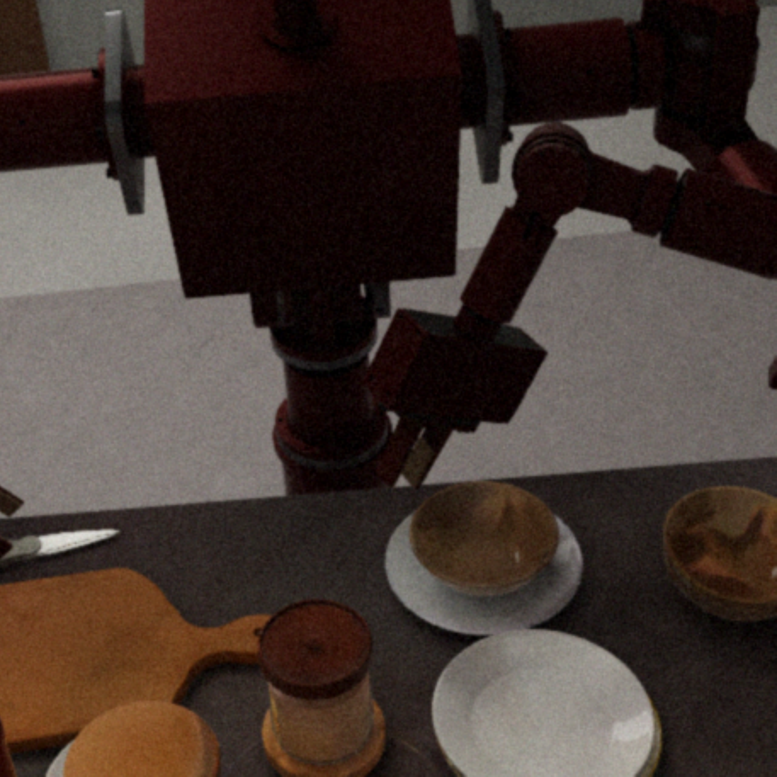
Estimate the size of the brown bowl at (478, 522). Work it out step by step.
Real size ≈ 13.1 cm
Edges: (409, 538), (558, 538)
Size in pixels = 558 − 409 = 149 px
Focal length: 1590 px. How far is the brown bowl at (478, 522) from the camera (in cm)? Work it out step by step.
Depth = focal length × real size ÷ size in pixels = 1590 × 13.1 ÷ 149 = 139.8 cm
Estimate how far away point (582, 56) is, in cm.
148.2
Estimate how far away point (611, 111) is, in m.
1.51
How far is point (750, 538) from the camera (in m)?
1.42
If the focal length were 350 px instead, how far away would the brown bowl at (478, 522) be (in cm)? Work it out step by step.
Depth = focal length × real size ÷ size in pixels = 350 × 13.1 ÷ 149 = 30.8 cm
